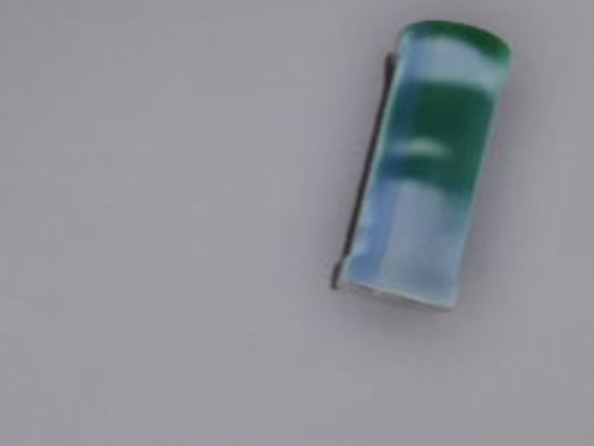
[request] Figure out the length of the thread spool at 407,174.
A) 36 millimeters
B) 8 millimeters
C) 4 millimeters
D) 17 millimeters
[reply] A) 36 millimeters
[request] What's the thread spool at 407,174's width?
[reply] 13 millimeters
